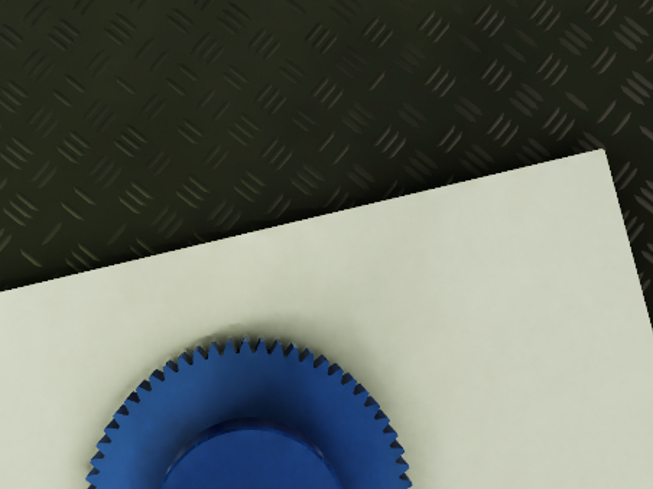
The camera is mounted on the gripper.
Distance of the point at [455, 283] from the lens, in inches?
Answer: 7.5in
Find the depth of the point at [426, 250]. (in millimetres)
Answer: 190mm
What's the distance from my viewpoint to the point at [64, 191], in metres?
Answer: 0.191m
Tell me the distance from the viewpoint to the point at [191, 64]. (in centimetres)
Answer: 19.4cm
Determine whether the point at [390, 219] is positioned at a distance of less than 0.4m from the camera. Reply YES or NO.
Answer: YES
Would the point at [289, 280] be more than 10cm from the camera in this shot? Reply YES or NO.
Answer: YES
